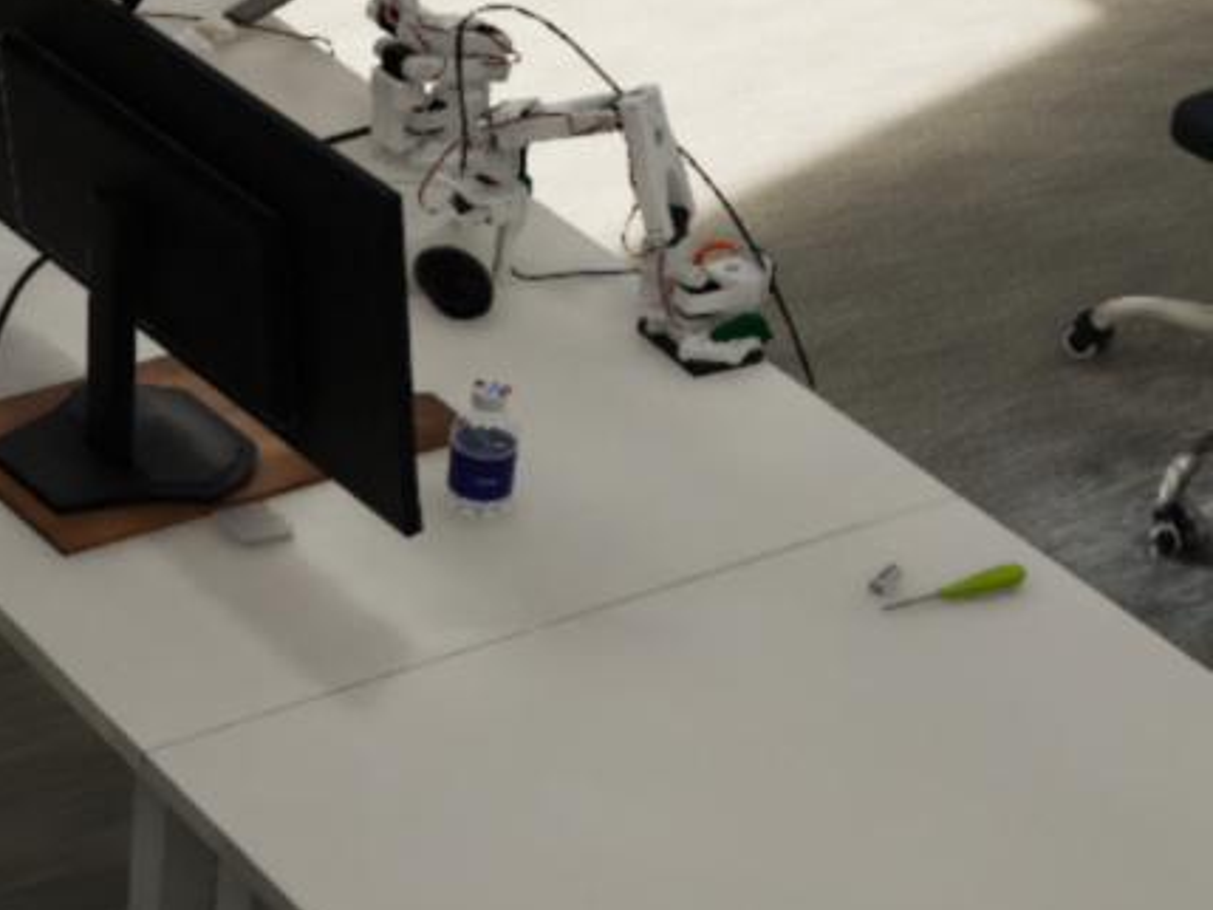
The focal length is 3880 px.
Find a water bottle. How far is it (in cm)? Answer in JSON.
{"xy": [482, 453], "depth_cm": 338.7}
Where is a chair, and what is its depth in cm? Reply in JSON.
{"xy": [1180, 529], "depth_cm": 478.9}
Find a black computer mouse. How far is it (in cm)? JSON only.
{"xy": [462, 284], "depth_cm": 374.7}
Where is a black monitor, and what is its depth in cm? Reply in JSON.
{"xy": [40, 105], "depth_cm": 339.9}
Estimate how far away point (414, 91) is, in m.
3.961
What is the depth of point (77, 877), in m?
4.122
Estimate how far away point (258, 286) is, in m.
3.187
